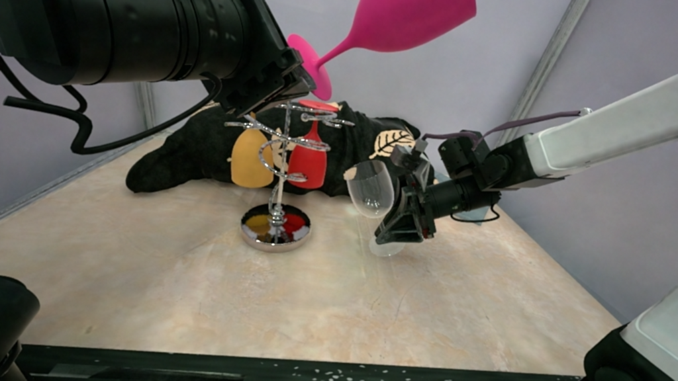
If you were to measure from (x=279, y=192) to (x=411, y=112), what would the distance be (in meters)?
0.598

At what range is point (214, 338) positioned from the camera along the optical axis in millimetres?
336

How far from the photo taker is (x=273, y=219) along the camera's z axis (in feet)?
1.696

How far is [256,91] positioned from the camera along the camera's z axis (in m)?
0.200

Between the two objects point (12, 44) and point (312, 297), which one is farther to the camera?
point (312, 297)

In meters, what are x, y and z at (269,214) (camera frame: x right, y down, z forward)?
(-0.140, 0.049, 0.530)

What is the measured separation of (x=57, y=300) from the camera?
13.45 inches

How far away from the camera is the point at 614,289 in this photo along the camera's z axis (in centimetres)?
56.8

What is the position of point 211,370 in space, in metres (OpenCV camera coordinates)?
(-0.149, 0.210, 0.306)

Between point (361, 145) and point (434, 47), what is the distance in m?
0.419

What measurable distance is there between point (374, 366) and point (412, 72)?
0.795 meters

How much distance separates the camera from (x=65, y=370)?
0.912 ft

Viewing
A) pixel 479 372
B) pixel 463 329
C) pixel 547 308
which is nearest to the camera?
pixel 479 372

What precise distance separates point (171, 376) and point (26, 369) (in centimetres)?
14.5

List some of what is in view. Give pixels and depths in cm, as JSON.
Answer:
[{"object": "clear wine glass", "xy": [370, 178], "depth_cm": 38.5}, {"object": "silver wine glass rack", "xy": [261, 227], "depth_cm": 50.0}]

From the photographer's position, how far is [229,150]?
1.933ft

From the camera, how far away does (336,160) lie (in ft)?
2.121

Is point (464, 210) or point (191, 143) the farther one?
point (191, 143)
